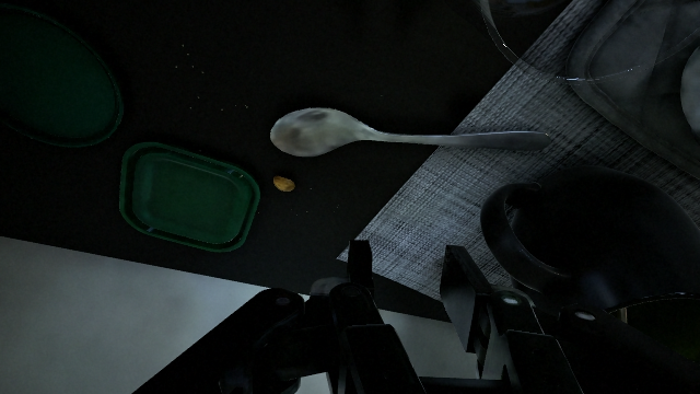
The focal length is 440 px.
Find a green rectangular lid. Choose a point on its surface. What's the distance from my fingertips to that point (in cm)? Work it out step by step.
Where the fingertips would meet: at (404, 265), depth ≈ 17.0 cm
Green rectangular lid: at (220, 220), depth ≈ 32.3 cm
Ahead = object depth − fingertip depth = 32.3 − 17.0 = 15.3 cm
Right of the fingertips ≈ -11.6 cm
Down from the fingertips ≈ -0.9 cm
Distance = √(ahead² + right² + down²) = √(15.3² + (-11.6)² + (-0.9)²) = 19.2 cm
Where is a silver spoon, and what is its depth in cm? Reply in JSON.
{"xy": [300, 125], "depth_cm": 26.3}
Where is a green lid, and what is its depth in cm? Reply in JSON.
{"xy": [51, 77], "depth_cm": 24.9}
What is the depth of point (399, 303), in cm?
39.4
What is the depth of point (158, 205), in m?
0.313
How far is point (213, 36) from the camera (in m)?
0.235
